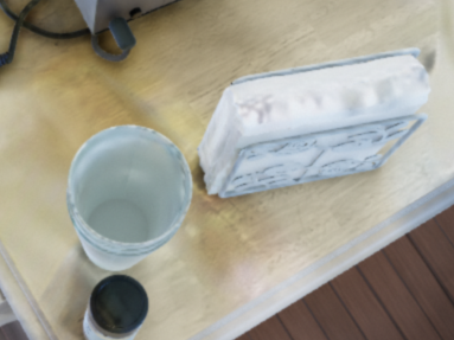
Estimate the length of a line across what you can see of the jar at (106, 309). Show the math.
Actual size ~ 4.3 cm
Edge pixels: (88, 300), (140, 326)
Apparent size = sqrt((140 - 88)**2 + (326 - 300)**2) = 58 px
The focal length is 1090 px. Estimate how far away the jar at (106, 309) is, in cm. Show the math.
Distance = focal length * actual size / apparent size = 1090 * 4.3 / 58 = 80.8 cm
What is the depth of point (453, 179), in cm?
98.0
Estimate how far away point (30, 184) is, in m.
0.94
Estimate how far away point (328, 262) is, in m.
0.94
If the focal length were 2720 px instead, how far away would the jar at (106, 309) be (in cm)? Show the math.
Distance = focal length * actual size / apparent size = 2720 * 4.3 / 58 = 201.7 cm
